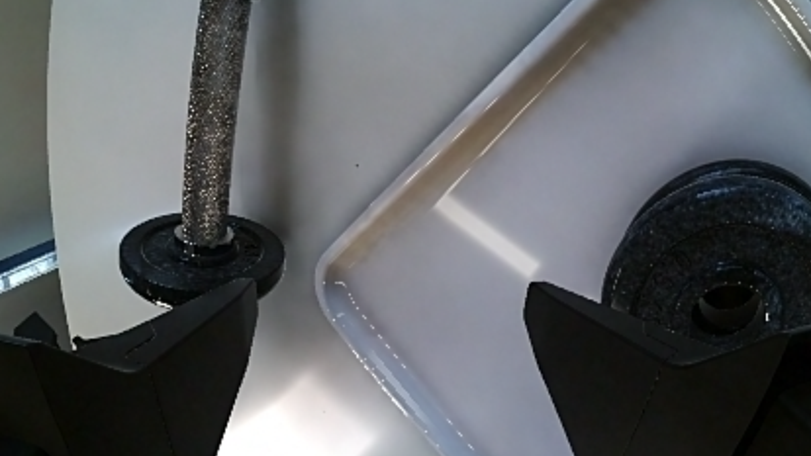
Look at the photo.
How far left/right, up/down and in/out from the fingertips is the silver dumbbell bar seen at [206, 136]?

left by 82 mm, up by 25 mm and forward by 114 mm

Where is the surface at [147, 145] left-right relative to the gripper fingers, and how far?

left by 176 mm

how far r the fingers from the surface at [445, 408]

around 158 mm

